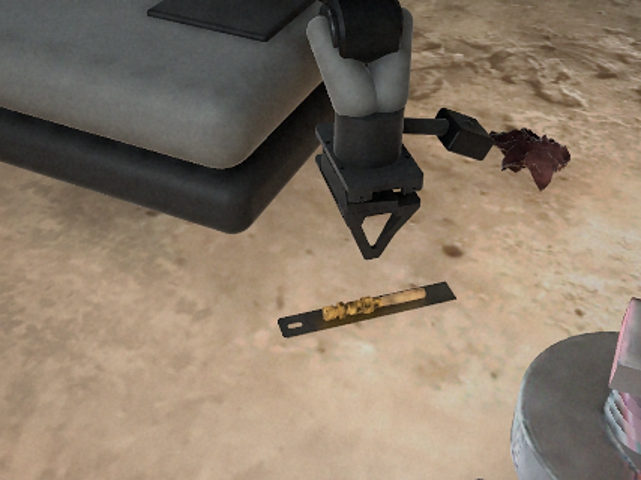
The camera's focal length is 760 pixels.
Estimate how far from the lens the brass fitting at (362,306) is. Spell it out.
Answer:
Seventy-six centimetres.
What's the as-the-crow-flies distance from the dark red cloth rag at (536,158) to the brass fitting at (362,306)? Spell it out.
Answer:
Thirty-two centimetres.
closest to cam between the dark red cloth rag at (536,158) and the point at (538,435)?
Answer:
The point at (538,435).
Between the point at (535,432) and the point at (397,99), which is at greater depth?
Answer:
The point at (397,99).
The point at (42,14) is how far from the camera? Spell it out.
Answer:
Eighty-four centimetres.
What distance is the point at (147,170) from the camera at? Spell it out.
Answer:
Seventy-seven centimetres.
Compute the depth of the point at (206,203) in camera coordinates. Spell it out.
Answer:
Seventy-six centimetres.
